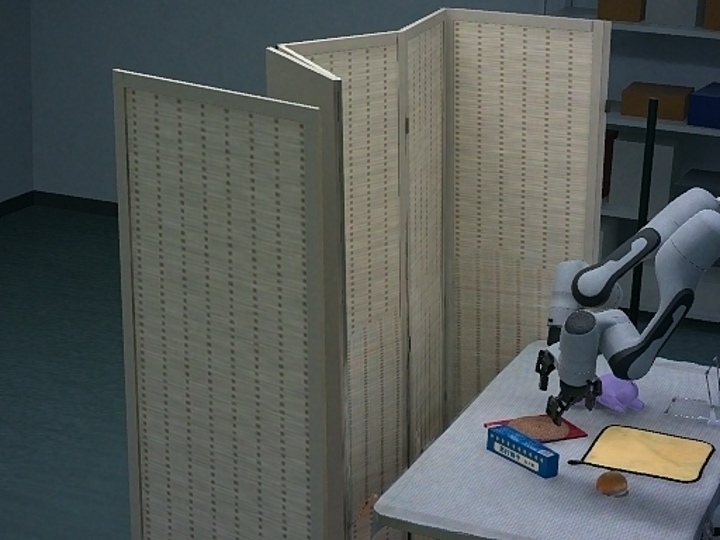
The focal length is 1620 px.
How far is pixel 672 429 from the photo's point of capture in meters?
4.24

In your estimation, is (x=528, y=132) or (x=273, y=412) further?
(x=528, y=132)

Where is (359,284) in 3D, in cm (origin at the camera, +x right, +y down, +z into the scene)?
(-0.2, 4.0, 434.4)

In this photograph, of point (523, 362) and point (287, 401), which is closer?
point (287, 401)

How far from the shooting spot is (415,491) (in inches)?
149.53

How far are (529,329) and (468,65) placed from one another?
2.682 feet

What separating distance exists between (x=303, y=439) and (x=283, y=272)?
366 mm

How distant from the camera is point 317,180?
325.4cm

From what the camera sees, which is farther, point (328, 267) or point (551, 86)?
point (551, 86)

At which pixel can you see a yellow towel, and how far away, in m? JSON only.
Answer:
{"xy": [671, 454], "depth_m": 4.059}

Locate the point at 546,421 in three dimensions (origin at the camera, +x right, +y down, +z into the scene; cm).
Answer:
(48.5, 39.3, 421.9)

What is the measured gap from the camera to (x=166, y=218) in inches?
139.78

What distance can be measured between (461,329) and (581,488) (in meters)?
1.21

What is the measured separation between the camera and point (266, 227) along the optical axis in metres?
3.38

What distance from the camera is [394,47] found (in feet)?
14.06

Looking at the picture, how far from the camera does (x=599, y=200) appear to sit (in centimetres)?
476.7

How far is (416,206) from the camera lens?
179.68 inches

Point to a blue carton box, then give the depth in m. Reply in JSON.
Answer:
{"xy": [518, 449], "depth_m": 3.961}

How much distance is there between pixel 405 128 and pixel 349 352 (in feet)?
2.04
